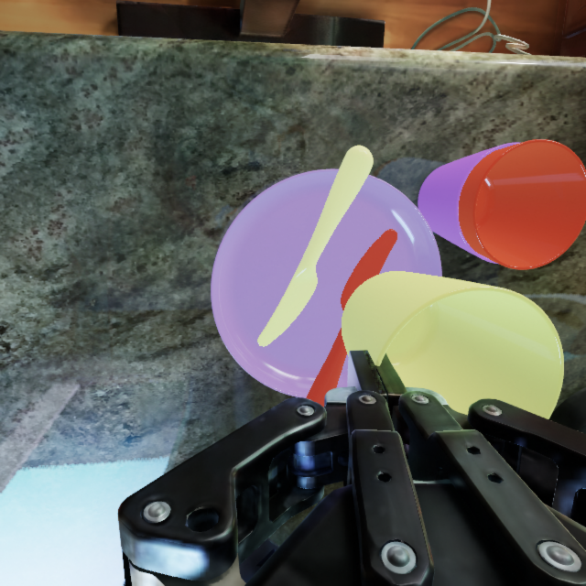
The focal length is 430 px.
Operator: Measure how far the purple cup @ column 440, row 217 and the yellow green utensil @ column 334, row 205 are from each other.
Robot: about 2.9 inches
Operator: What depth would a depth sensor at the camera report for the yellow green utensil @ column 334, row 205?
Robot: about 12.5 inches
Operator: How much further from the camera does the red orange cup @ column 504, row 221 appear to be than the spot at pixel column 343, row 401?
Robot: about 7.6 inches
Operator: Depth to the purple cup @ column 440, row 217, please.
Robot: about 11.8 inches
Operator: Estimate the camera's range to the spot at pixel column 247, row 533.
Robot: about 4.0 inches
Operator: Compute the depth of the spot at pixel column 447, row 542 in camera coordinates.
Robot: about 3.1 inches
